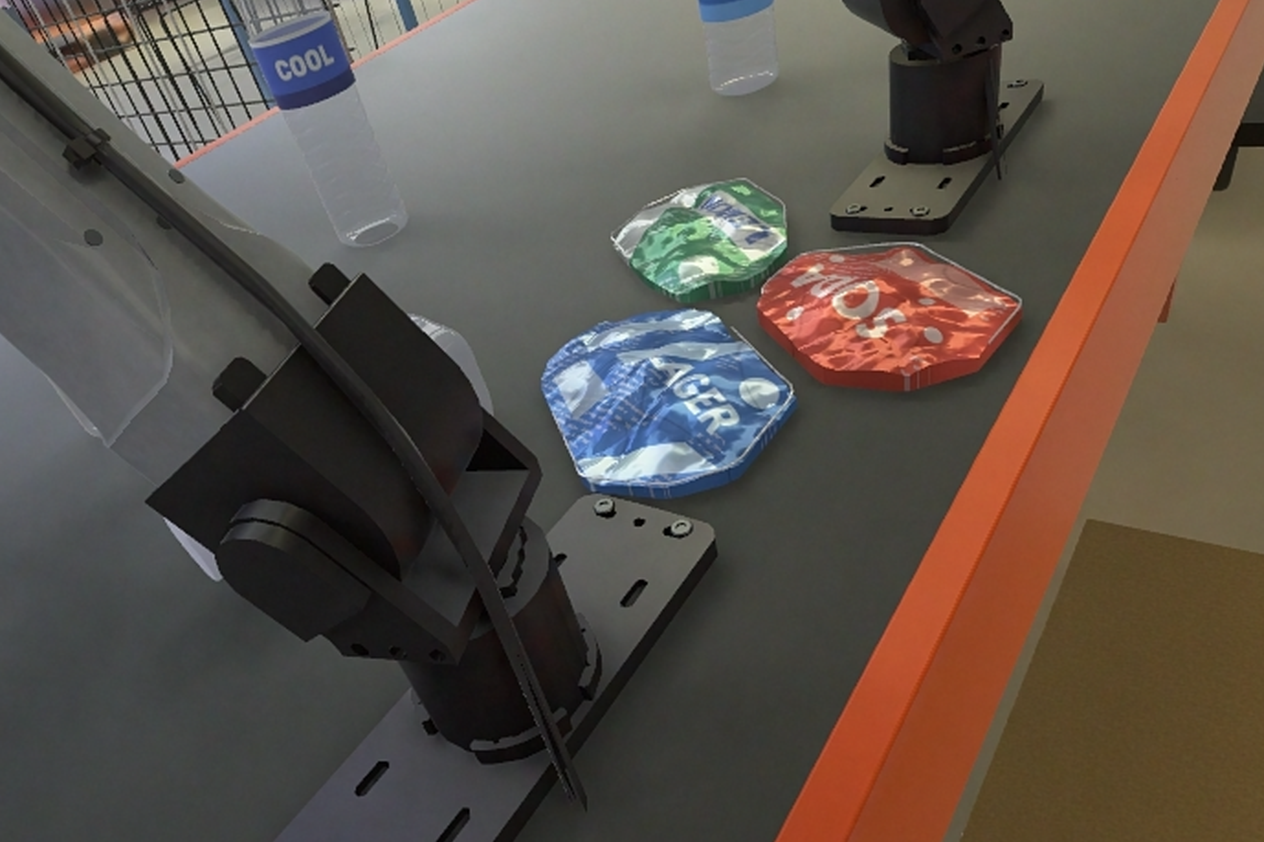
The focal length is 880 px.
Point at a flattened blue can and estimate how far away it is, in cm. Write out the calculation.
Location: (683, 437)
Opposite edges: (567, 446), (764, 358)
Size in pixels = √((764 − 567)² + (446 − 358)²) = 216 px
Actual size ≈ 10.9 cm
Depth = focal length × actual size / size in pixels = 880 × 10.9 / 216 = 44.4 cm
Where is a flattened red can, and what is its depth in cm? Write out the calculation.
Location: (839, 331)
Opposite edges: (757, 316), (1021, 316)
Size in pixels = 1021 − 757 = 264 px
Actual size ≈ 12.5 cm
Depth = focal length × actual size / size in pixels = 880 × 12.5 / 264 = 41.7 cm
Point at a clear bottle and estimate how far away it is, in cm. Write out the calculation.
Location: (732, 63)
Opposite edges: (706, 44), (775, 38)
Size in pixels = √((775 − 706)² + (44 − 38)²) = 69 px
Actual size ≈ 5.6 cm
Depth = focal length × actual size / size in pixels = 880 × 5.6 / 69 = 71.4 cm
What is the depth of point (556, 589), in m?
0.283
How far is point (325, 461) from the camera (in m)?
0.221
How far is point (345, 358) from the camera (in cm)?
23.7
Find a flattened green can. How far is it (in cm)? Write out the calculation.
Location: (729, 255)
Opposite edges: (622, 258), (786, 225)
Size in pixels = √((786 − 622)² + (258 − 225)²) = 167 px
Actual size ≈ 10.4 cm
Depth = focal length × actual size / size in pixels = 880 × 10.4 / 167 = 54.8 cm
